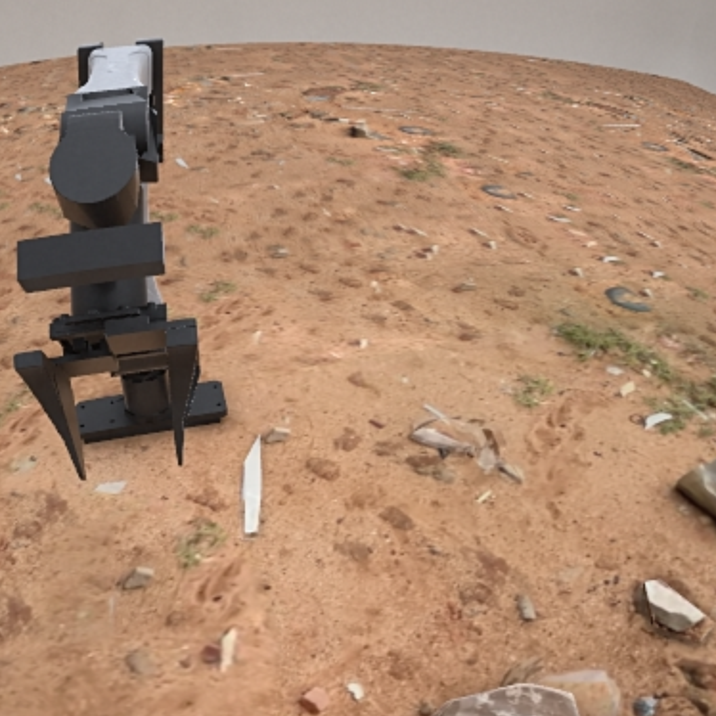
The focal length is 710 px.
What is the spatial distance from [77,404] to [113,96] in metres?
0.485

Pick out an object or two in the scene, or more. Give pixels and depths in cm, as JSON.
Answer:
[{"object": "white stone", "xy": [690, 617], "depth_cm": 64.4}]

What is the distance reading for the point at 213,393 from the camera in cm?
92.5

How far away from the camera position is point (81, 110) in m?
0.495

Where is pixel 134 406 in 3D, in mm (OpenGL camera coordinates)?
(-280, -54, -864)

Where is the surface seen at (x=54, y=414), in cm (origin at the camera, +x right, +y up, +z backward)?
(-21.4, -3.3, -46.9)

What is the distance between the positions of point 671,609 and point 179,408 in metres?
0.528

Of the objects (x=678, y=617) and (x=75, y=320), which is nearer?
(x=75, y=320)

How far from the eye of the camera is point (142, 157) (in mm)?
506

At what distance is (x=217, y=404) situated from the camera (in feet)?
2.978

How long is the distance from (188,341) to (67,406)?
117 millimetres

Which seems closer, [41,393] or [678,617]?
[41,393]

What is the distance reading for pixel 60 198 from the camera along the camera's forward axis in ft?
1.374

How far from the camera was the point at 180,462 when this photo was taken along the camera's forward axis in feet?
1.695

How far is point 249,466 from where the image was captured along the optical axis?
836 millimetres

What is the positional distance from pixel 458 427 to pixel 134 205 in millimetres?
566

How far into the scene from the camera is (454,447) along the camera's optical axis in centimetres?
88.2
